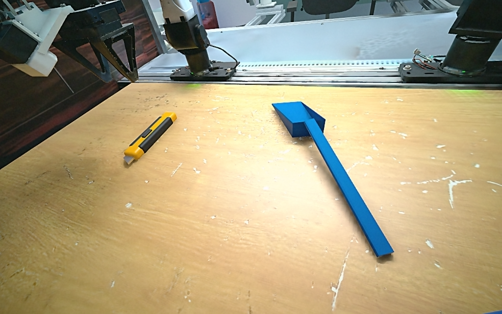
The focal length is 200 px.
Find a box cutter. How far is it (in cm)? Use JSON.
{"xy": [138, 143], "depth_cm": 38.9}
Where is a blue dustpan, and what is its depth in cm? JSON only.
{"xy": [297, 124], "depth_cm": 34.0}
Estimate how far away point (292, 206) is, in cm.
26.8
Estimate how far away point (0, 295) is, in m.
0.24
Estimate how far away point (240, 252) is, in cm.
23.6
